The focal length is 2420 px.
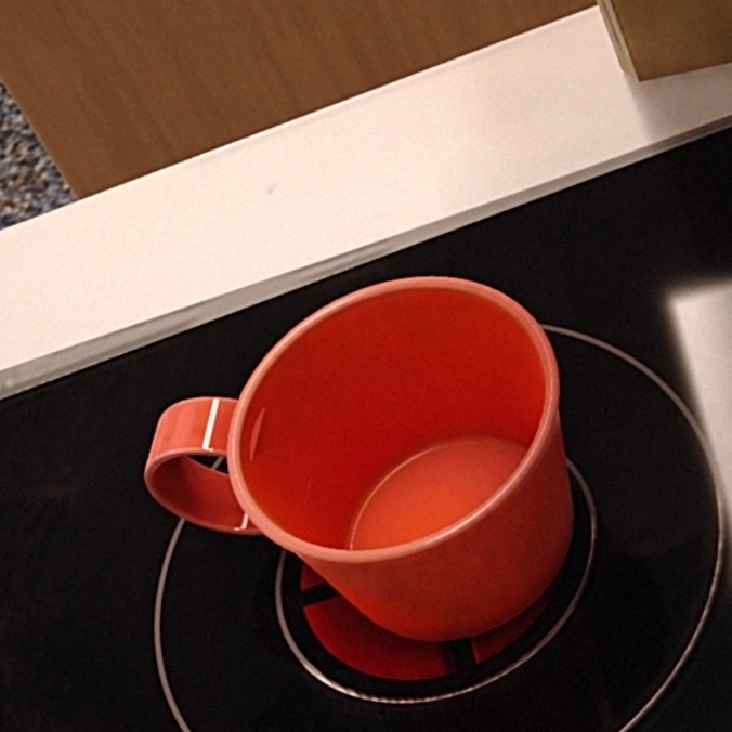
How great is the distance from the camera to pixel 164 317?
495 millimetres

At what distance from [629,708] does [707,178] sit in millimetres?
117

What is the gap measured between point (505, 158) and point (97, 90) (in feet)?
1.01

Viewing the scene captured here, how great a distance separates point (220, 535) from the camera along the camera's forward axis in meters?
0.46

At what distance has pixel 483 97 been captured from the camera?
1.672 feet

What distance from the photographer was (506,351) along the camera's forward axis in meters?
0.42

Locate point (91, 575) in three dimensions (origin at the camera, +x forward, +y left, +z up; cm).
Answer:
(46.0, 5.2, -4.0)

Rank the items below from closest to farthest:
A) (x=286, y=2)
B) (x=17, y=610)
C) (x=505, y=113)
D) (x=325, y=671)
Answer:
(x=325, y=671), (x=17, y=610), (x=505, y=113), (x=286, y=2)

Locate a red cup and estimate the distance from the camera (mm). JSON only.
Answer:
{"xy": [329, 438], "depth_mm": 438}

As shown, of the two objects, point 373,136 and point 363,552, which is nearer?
point 363,552

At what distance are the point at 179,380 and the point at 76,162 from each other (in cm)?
32.8

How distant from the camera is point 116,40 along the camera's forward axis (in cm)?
76.3

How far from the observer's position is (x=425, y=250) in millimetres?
483

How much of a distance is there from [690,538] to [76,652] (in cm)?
11.7

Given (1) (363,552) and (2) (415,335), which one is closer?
(1) (363,552)

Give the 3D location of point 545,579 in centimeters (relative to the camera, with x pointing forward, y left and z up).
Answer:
(42.1, -3.1, -3.7)

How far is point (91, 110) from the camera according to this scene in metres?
0.78

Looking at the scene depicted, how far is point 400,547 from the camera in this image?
0.39m
